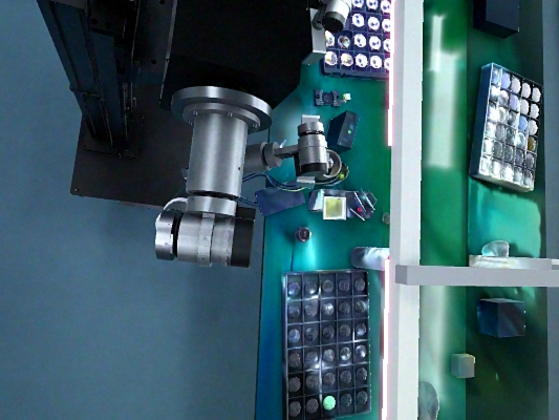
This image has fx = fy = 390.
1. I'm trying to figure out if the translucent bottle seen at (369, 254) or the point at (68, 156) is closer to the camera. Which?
The translucent bottle seen at (369, 254)
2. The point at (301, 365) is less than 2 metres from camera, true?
Yep
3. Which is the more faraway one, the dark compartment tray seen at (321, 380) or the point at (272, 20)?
The dark compartment tray seen at (321, 380)
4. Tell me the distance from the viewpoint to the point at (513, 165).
About 1.49 metres
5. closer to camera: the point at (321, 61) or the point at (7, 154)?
The point at (321, 61)
